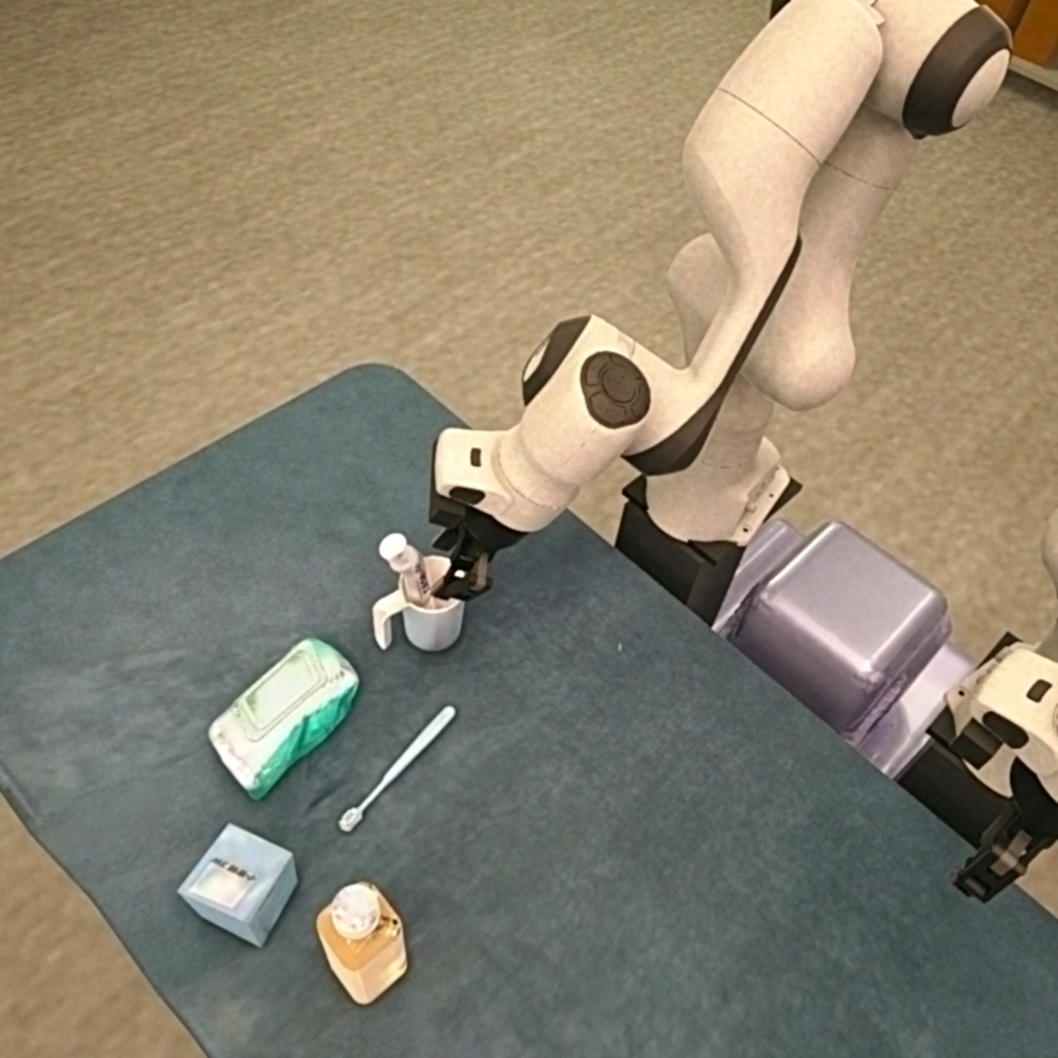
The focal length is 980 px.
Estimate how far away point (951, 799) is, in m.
1.209
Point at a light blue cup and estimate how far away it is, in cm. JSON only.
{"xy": [441, 631], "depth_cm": 116.3}
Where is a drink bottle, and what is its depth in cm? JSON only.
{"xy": [378, 963], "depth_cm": 88.5}
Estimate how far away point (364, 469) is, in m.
1.374
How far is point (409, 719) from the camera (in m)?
1.147
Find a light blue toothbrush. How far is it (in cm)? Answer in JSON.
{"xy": [444, 716], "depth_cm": 114.4}
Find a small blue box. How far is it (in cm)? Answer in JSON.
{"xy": [247, 888], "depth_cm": 93.6}
